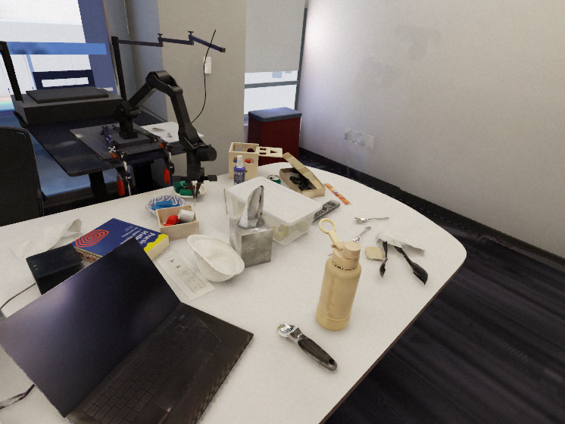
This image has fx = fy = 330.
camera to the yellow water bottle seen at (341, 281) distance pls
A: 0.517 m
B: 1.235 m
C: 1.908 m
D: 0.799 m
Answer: D
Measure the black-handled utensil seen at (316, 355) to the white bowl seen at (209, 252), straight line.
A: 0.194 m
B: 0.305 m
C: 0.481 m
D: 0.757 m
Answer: C
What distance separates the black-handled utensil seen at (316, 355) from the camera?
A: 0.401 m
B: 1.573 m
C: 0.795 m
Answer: C
